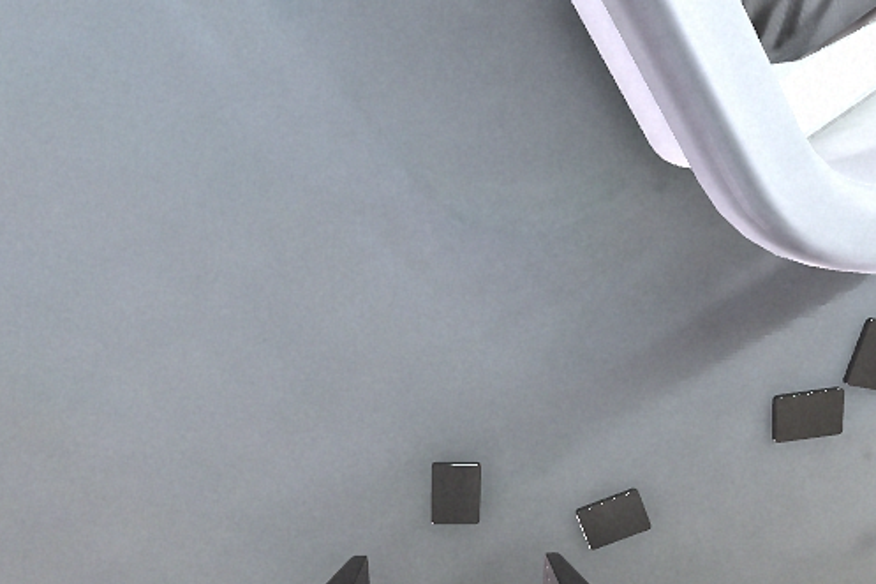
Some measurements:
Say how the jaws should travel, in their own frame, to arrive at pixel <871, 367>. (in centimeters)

11.0 to the right / 3.1 up / 3.6 forward

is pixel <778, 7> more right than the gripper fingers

yes

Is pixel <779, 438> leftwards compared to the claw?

no

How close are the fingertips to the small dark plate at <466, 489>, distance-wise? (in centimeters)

3.4

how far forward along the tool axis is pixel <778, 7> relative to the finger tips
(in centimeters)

3.2

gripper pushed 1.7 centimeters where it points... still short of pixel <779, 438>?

yes

